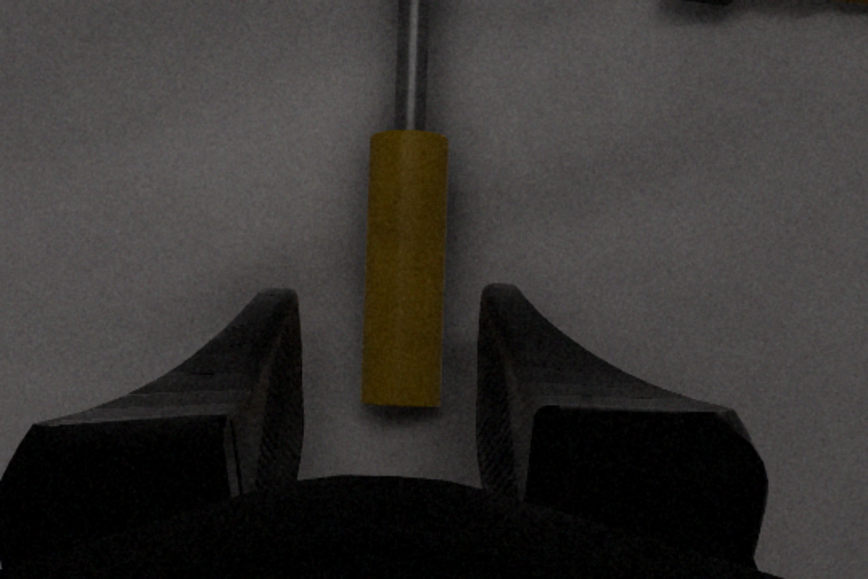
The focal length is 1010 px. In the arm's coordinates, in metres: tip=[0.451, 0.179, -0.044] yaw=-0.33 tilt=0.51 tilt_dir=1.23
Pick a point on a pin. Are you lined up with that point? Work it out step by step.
Pin: at (418, 187)
Where the gripper would land: (390, 345)
Error right in the image ≈ 0.005 m
Error up in the image ≈ 0.028 m
Image right, in the arm's axes = (cos(yaw), sin(yaw)) = (cos(-0.33), sin(-0.33)) = (0.946, -0.324)
Image up, in the arm's axes = (-sin(yaw), cos(yaw)) = (0.324, 0.946)
Move = error right × image right + error up × image up = 0.005 × (0.946, -0.324) + 0.028 × (0.324, 0.946) = (0.014, 0.025) m
New position = tip + move = (0.451, 0.179) + (0.014, 0.025) = (0.465, 0.204) m
Distance to move = √(0.014² + 0.025²) = 0.029 m
Lined up (within 0.02 m)? 0.029 ≥ 0.02, so no
